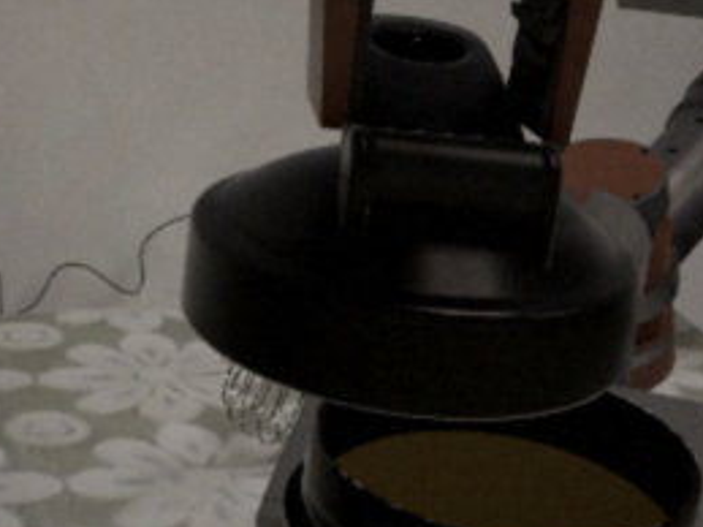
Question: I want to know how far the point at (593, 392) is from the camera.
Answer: 26.4 centimetres

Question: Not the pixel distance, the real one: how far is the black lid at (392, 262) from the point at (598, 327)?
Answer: 4.0 centimetres

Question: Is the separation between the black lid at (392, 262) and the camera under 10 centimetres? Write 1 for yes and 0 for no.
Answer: 0

